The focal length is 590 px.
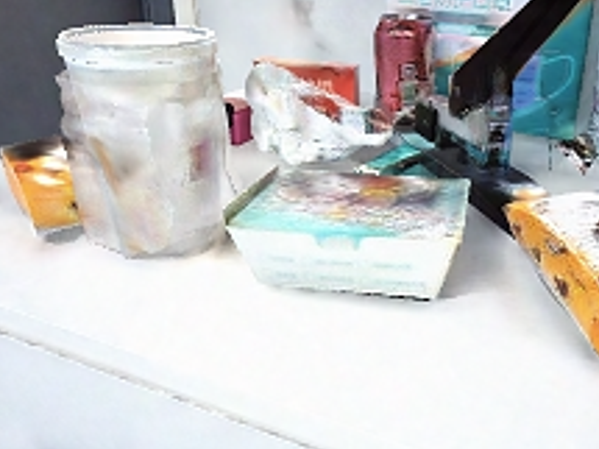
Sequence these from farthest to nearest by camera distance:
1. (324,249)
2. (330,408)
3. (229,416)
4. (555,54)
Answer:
1. (555,54)
2. (324,249)
3. (229,416)
4. (330,408)

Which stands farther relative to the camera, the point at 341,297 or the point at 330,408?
the point at 341,297

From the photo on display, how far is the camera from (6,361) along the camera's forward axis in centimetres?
37.0

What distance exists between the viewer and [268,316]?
0.324 meters

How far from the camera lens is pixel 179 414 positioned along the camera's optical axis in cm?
30.2

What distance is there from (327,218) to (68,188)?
7.21 inches

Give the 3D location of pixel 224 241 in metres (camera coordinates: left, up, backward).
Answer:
(0.047, -0.012, -0.412)

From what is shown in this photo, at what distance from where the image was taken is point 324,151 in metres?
0.538

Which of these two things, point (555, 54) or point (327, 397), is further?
point (555, 54)

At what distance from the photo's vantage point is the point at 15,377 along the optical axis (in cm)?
37.3

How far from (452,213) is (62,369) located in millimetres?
231

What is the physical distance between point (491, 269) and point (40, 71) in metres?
1.015

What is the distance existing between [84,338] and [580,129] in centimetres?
54.3

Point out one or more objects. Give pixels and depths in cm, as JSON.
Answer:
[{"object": "food box", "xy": [288, 249], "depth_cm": 33.4}, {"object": "plastic-wrapped container", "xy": [157, 87], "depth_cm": 33.2}]

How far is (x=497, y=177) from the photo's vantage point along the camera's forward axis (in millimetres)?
462

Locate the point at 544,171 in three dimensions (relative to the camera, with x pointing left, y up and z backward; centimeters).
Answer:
(-22.8, 4.9, -52.0)

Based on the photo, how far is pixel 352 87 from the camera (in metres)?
0.732

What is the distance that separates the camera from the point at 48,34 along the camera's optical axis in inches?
44.62
